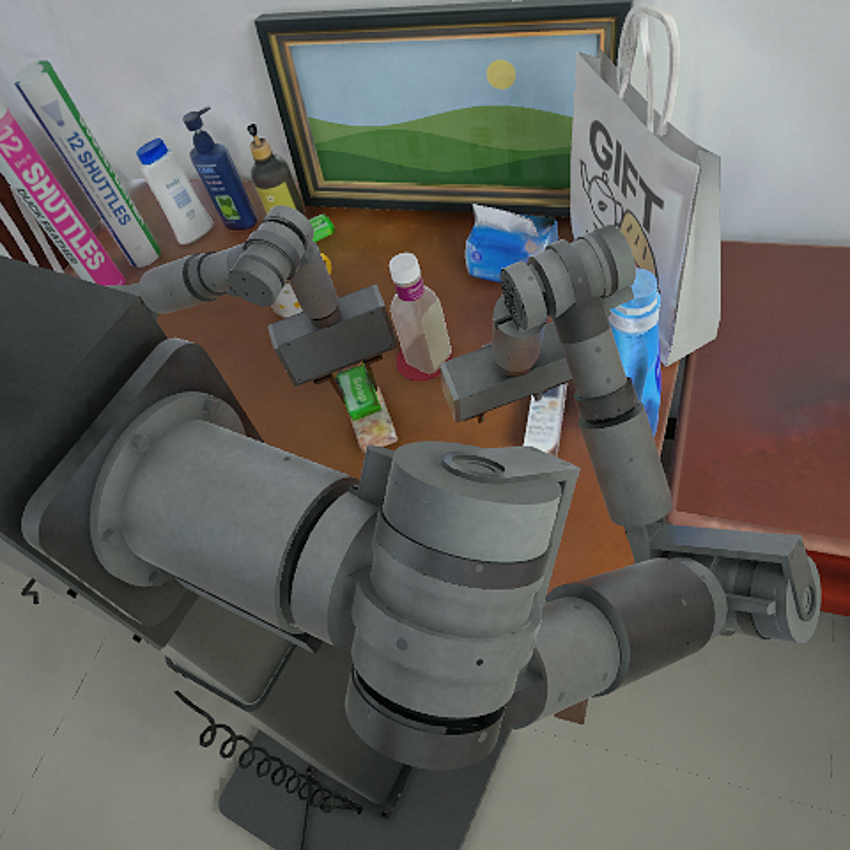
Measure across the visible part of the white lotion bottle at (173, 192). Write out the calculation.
Actual size ≈ 17.3 cm
Opposite edges: (156, 161), (200, 238)
Size in pixels = √((200 − 156)² + (238 − 161)²) = 89 px
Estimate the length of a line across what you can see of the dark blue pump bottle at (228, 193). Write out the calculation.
Actual size ≈ 17.0 cm
Opposite edges: (208, 152), (247, 230)
Size in pixels = √((247 − 208)² + (230 − 152)²) = 87 px
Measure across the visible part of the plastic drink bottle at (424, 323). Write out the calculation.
Actual size ≈ 7.4 cm
Opposite edges: (396, 332), (444, 317)
Size in pixels = √((444 − 396)² + (332 − 317)²) = 50 px
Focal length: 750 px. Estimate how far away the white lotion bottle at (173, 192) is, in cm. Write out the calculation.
Distance = focal length × actual size ÷ size in pixels = 750 × 17.3 ÷ 89 = 145.8 cm
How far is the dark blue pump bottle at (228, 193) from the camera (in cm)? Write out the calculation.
Distance = focal length × actual size ÷ size in pixels = 750 × 17.0 ÷ 87 = 146.6 cm
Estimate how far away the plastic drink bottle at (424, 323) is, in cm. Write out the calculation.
Distance = focal length × actual size ÷ size in pixels = 750 × 7.4 ÷ 50 = 111.0 cm
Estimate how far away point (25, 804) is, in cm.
166.6
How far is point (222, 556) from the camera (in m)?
0.44
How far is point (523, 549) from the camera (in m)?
0.38
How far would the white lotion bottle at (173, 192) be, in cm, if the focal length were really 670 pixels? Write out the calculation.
Distance = focal length × actual size ÷ size in pixels = 670 × 17.3 ÷ 89 = 130.2 cm
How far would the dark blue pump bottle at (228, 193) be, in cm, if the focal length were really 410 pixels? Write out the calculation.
Distance = focal length × actual size ÷ size in pixels = 410 × 17.0 ÷ 87 = 80.1 cm
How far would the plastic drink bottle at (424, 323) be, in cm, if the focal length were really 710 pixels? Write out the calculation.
Distance = focal length × actual size ÷ size in pixels = 710 × 7.4 ÷ 50 = 105.1 cm
